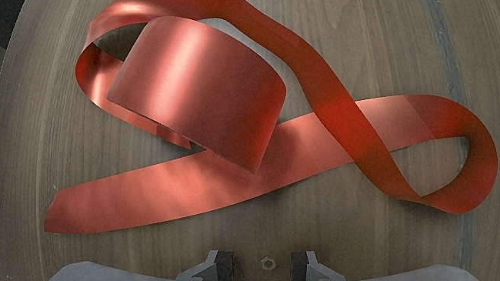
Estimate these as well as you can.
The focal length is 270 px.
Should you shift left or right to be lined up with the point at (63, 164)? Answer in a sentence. To reach the point at (63, 164), the hand has to go left.
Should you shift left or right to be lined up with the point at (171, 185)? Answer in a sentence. To reach the point at (171, 185), the hand has to go left.
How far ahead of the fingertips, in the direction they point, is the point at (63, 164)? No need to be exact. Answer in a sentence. To be level with the point at (63, 164), the gripper must still advance 2 centimeters.
